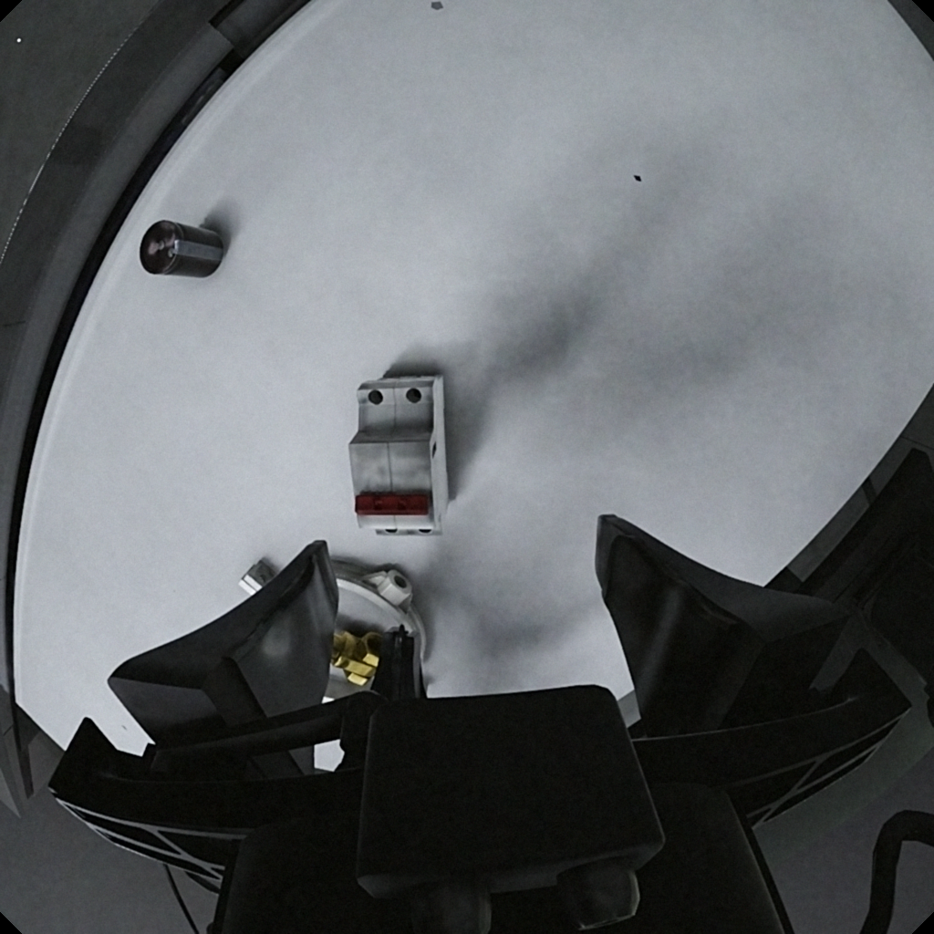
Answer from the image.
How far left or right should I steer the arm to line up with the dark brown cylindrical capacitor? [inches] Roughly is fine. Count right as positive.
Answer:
-6
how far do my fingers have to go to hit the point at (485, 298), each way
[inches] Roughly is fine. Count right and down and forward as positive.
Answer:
+1, -3, +5
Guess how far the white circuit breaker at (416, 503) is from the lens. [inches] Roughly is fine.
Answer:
7
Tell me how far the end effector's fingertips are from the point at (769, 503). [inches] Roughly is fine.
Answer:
9
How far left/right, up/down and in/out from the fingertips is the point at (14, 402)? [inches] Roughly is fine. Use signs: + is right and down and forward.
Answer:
-13, -1, +5
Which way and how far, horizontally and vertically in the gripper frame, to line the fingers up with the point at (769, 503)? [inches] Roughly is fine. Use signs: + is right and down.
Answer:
+8, +2
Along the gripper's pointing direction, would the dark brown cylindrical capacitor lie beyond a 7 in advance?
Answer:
no
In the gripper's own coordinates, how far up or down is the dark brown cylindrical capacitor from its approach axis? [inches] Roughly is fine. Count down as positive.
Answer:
-4
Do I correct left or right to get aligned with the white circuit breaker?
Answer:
left
